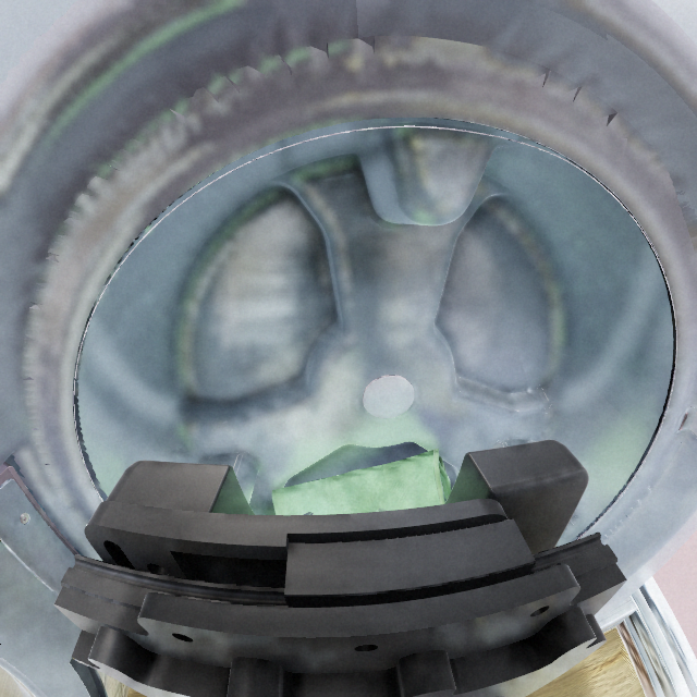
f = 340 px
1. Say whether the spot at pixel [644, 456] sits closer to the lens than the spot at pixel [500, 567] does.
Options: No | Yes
No
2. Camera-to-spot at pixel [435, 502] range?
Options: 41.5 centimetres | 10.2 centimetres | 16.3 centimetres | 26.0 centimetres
16.3 centimetres
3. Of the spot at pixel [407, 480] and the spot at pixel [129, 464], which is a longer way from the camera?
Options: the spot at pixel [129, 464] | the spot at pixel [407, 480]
the spot at pixel [407, 480]
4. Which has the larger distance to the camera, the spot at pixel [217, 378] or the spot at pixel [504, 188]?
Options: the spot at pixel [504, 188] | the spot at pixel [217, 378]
the spot at pixel [217, 378]
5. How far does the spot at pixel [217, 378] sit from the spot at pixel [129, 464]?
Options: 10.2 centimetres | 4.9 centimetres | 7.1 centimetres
7.1 centimetres
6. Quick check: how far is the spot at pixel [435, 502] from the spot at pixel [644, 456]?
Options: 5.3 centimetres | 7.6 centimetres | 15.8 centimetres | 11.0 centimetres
11.0 centimetres
